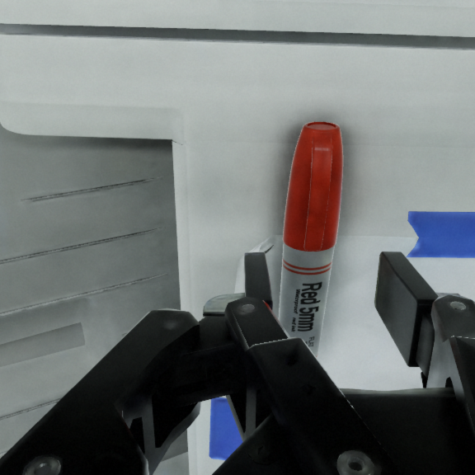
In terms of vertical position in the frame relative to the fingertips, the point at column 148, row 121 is further up.
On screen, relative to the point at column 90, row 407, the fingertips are higher.
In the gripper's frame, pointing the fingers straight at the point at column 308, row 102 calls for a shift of 0.2cm to the left and 5.6cm up.
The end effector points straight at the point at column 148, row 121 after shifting 6.3cm to the left and 4.9cm up.
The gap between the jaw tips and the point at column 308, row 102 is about 6.5cm.
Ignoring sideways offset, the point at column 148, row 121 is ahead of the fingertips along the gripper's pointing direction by 3.8cm.
